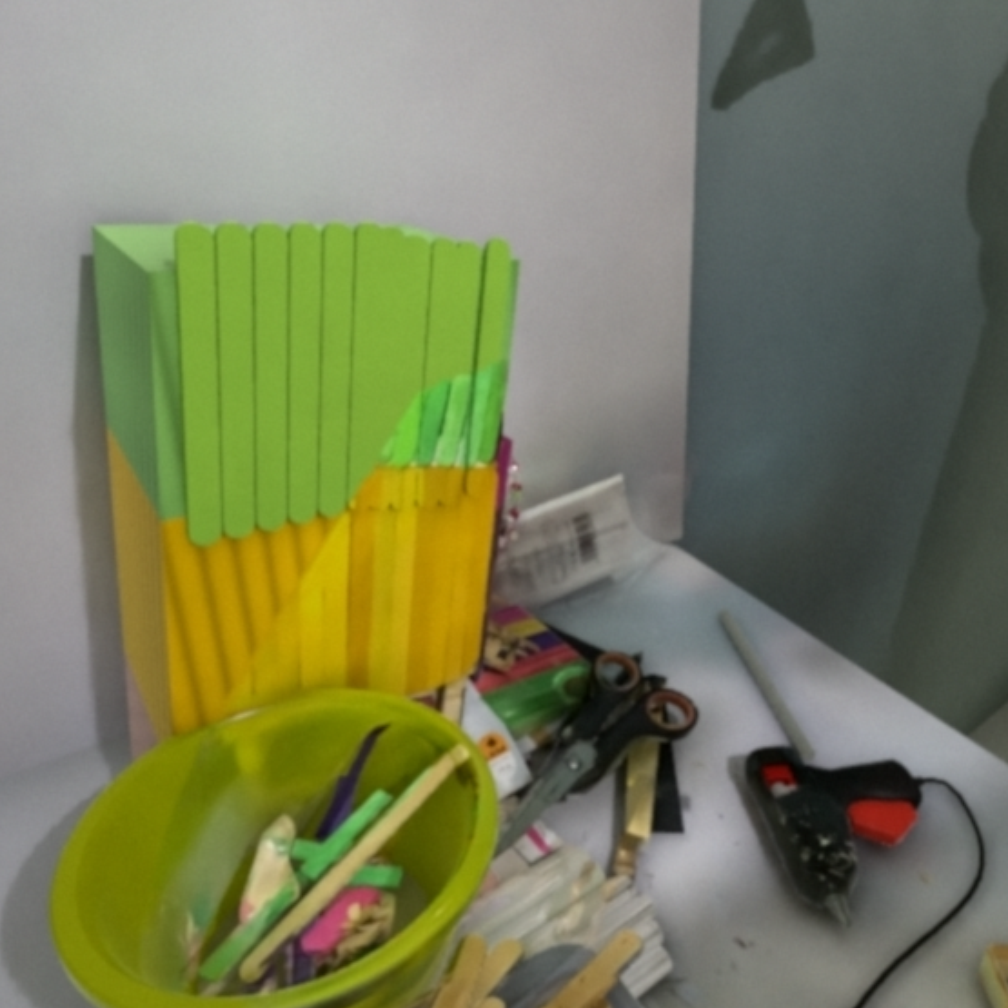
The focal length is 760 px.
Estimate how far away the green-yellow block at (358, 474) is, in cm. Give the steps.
Actual span ≈ 15.3 cm
Edges: (112, 493), (509, 463)
Span in the image = sqrt((509 - 112)^2 + (493 - 463)^2) = 398 px
Distance from the camera = focal length * actual span / span in the image = 760 * 15.3 / 398 = 29.2 cm
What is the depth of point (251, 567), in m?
0.264
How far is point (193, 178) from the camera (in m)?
0.317
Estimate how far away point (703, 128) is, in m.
0.481
